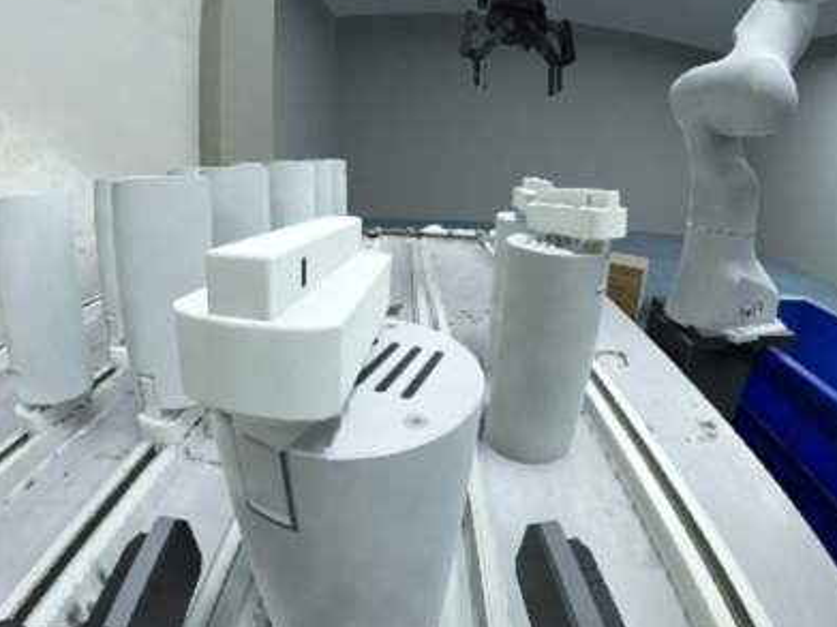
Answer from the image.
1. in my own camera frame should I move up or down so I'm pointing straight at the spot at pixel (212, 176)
up
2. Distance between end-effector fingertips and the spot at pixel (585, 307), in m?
0.214 m
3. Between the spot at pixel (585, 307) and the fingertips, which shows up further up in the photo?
the spot at pixel (585, 307)
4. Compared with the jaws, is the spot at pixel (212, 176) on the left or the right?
left
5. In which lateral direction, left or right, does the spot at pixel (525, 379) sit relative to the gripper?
right
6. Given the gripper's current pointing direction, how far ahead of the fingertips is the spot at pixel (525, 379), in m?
0.169 m
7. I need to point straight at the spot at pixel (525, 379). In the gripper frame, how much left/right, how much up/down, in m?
right by 0.109 m and down by 0.054 m
